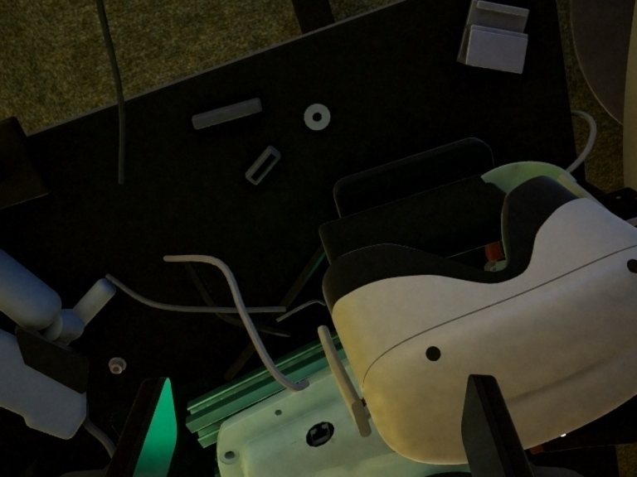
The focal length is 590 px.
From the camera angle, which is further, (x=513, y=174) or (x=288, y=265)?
(x=288, y=265)

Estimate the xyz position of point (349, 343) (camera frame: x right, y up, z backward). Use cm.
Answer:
(1.6, -5.3, -29.5)

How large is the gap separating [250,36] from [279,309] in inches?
31.54

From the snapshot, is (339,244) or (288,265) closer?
(339,244)

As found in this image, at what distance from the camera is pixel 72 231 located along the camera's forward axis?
1.430 feet

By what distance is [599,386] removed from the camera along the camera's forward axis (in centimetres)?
26.9

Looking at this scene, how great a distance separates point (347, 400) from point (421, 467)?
132 millimetres

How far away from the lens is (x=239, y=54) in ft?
3.632

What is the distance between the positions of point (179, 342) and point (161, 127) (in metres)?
0.179

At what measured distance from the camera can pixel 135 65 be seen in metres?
1.089

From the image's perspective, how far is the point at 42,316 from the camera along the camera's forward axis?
1.380 feet

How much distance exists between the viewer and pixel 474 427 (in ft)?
0.471

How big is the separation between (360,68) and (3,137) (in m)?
0.246

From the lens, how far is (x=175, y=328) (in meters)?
0.481

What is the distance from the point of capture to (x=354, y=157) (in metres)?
0.443

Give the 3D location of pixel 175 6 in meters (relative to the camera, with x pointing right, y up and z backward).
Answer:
(-0.257, 0.419, -1.059)

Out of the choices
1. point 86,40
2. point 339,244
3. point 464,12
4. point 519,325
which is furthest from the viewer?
point 86,40
